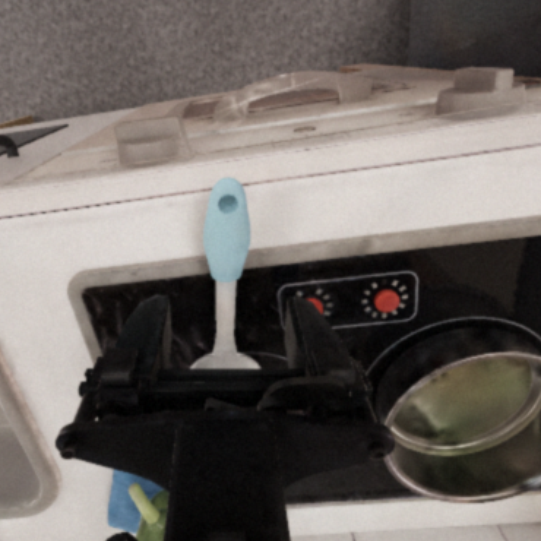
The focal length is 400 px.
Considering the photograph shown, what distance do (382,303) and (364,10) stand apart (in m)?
0.689

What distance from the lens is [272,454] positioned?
0.368 feet

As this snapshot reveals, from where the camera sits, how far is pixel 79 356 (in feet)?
0.711

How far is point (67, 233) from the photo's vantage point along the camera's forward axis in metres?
0.181

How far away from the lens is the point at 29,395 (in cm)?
22.8

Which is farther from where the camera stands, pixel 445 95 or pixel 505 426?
pixel 505 426

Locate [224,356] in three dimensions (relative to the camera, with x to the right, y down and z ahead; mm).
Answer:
(-27, 44, 215)

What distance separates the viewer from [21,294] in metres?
0.195

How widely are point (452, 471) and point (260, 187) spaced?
19.5cm

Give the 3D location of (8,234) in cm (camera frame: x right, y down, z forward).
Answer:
(-12.8, -1.8, 17.8)

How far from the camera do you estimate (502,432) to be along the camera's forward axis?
257mm

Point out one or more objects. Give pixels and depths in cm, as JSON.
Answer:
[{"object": "silver metal pan", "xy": [518, 418], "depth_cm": 25.3}, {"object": "scoop", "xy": [234, 212], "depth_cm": 15.2}, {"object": "toy oven door", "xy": [345, 86], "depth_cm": 29.9}]

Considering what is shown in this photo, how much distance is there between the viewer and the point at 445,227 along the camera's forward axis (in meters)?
0.196

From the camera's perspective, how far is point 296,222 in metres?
0.189

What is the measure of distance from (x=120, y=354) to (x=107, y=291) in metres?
0.067

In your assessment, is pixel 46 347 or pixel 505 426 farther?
pixel 505 426

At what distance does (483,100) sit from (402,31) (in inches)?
24.61

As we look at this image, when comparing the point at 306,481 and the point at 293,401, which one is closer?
the point at 293,401
